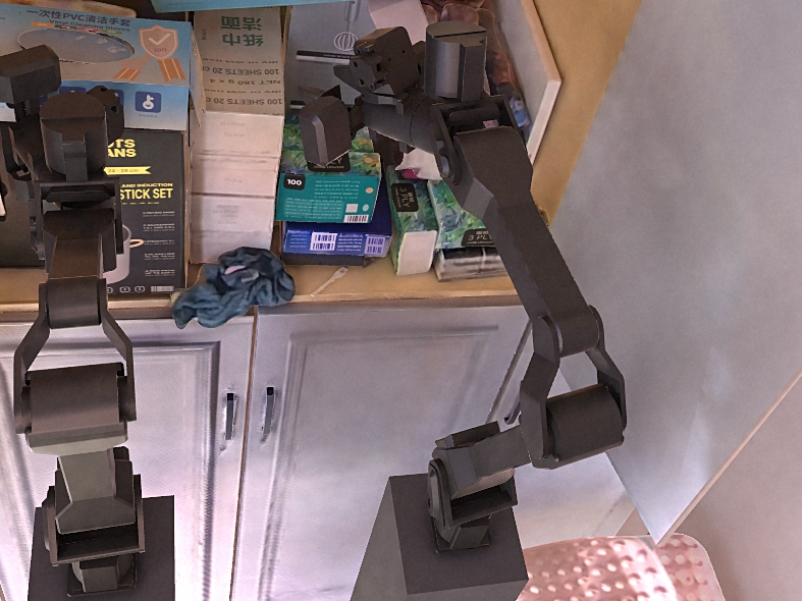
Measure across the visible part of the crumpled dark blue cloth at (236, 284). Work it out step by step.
Actual size ~ 16.3 cm
Edges: (172, 307), (285, 267)
Size in pixels = sqrt((285 - 172)**2 + (307 - 267)**2) = 120 px
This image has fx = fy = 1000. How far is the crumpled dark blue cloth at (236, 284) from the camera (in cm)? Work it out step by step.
Depth = focal length * actual size / size in pixels = 1000 * 16.3 / 120 = 135.8 cm
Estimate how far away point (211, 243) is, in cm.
140.2
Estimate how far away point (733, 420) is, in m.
1.12
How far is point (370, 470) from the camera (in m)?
1.83
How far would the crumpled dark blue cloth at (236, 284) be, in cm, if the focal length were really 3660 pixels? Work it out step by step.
Depth = focal length * actual size / size in pixels = 3660 * 16.3 / 120 = 497.1 cm
